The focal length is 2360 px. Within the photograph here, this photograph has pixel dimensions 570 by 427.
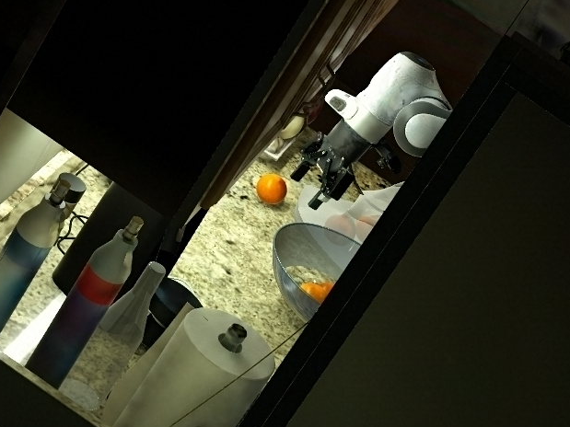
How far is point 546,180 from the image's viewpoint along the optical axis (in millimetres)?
3135

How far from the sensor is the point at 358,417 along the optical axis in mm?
3346

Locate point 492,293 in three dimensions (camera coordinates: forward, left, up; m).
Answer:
(3.216, -0.282, -0.108)

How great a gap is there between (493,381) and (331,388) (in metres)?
0.236

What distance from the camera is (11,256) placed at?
3.587 meters

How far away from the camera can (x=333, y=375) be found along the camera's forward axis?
10.937 feet

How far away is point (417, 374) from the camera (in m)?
3.294

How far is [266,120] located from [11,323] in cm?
73.7

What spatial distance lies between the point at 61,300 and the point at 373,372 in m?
0.853

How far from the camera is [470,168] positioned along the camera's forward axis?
10.369 feet

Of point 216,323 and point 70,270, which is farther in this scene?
point 70,270

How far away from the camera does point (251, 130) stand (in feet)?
11.014

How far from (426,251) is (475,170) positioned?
14.1cm

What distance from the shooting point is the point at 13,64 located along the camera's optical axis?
3.291m

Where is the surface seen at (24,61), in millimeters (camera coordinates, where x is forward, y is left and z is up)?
(3348, 369, 216)

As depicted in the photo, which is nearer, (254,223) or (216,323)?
(216,323)

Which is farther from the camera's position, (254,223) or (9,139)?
(254,223)
